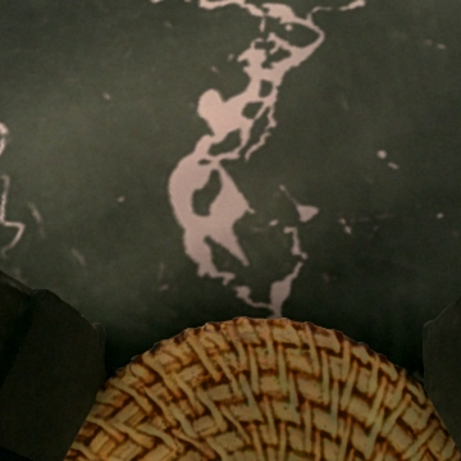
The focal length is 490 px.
Operator: how far is pixel (302, 241) off the gripper centerline, left or right in meters? Answer in JSON. Count right as positive.
Robot: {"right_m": 0.009}
Operator: What's the distance to pixel (50, 275) from the camera position in meters? Answer in JSON.
Robot: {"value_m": 0.109}
Operator: Is pixel (50, 275) sitting left or right of the fingertips? Answer in JSON.
Robot: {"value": "left"}
Operator: Looking at the wrist camera feed, what's the up/down separation between pixel (50, 275) and the gripper's pointing line in meters? Answer in JSON. Use signs: + is down.
Robot: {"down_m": -0.004}
